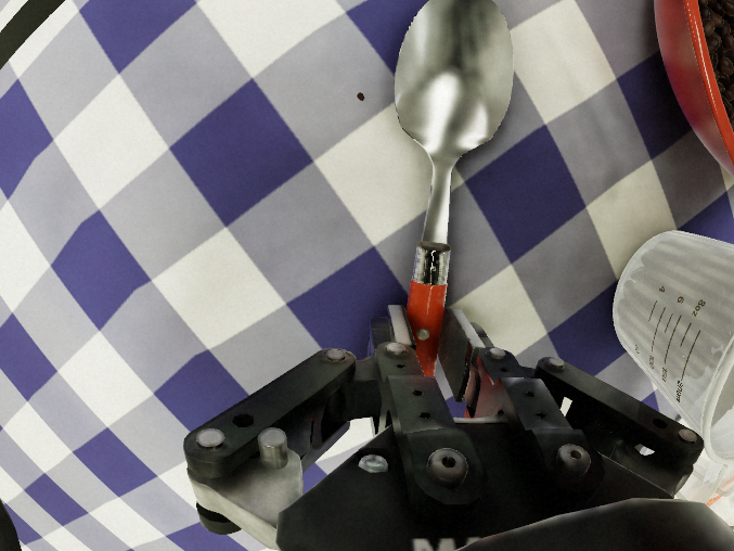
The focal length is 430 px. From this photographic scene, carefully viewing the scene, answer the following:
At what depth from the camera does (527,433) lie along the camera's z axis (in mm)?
82

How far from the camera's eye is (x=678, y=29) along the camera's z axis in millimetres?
106

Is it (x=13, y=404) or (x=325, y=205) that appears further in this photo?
(x=13, y=404)

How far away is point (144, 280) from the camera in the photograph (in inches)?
6.60

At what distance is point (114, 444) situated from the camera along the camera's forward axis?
0.644ft

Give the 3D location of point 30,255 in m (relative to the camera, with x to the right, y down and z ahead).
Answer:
(-0.160, -0.009, 0.160)

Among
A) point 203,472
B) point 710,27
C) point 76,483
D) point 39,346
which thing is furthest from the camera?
point 76,483

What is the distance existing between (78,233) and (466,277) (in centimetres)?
17.0

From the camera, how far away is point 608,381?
0.197 metres

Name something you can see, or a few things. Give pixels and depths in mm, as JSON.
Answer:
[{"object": "red bowl", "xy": [682, 24], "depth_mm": 102}, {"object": "spoon", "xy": [443, 81], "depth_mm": 140}]

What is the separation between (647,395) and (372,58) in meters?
0.226

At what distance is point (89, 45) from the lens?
0.134 m

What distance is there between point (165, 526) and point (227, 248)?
0.631 feet

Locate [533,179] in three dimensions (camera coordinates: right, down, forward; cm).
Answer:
(6.8, -3.9, 16.2)

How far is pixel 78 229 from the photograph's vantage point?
0.159 m

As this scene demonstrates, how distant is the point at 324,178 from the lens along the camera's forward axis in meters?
0.159

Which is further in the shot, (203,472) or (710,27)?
(710,27)

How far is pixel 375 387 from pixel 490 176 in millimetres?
94
